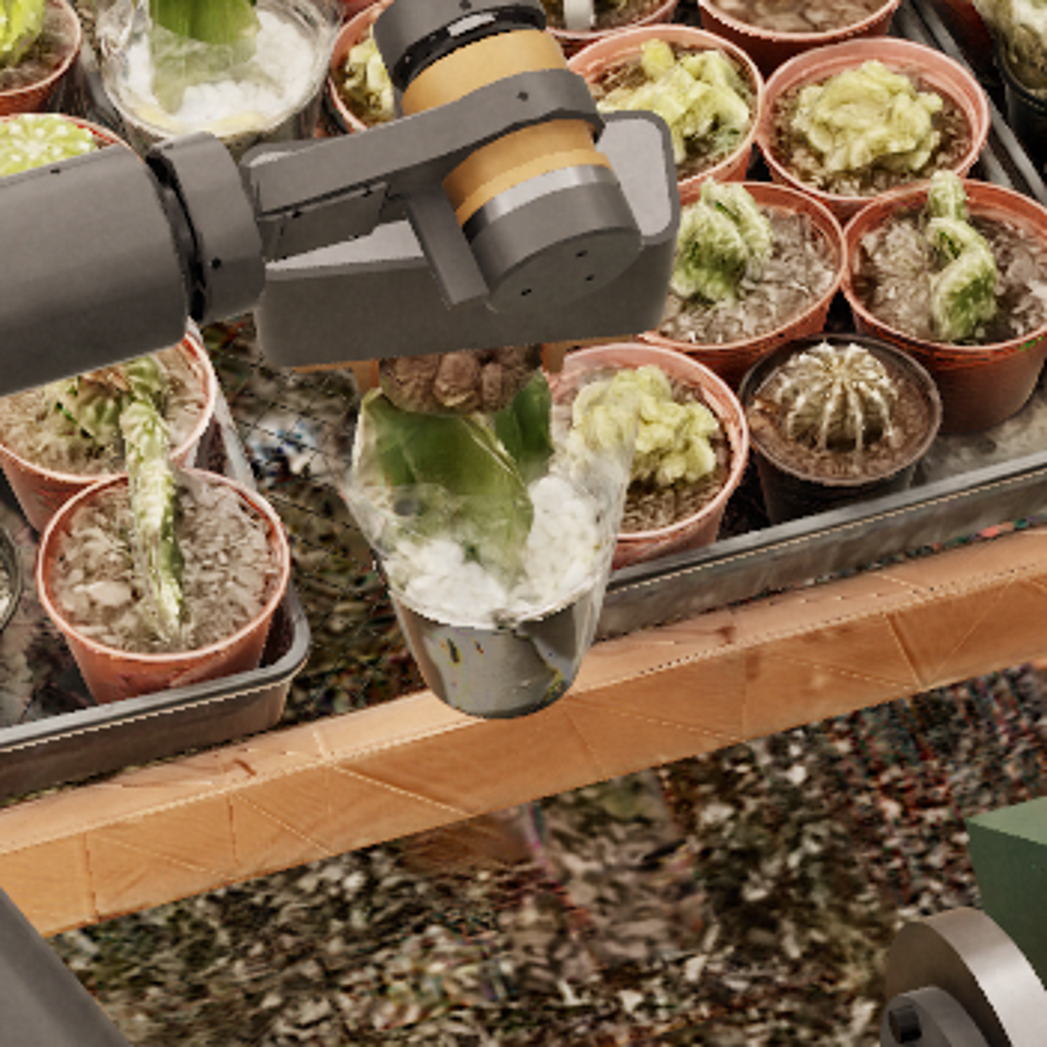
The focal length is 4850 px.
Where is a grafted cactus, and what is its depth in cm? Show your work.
Pixel: (496, 460)
Edge pixels: (343, 499), (614, 551)
Span in pixels = √((614 − 343)² + (551 − 499)²) = 276 px
Actual span ≈ 10.3 cm
Distance = focal length × actual span ÷ span in pixels = 4850 × 10.3 ÷ 276 = 181.0 cm
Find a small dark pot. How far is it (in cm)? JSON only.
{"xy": [872, 401], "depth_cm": 193.9}
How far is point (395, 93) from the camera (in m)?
1.49
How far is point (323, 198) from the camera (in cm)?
141.6
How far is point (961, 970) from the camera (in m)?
1.30
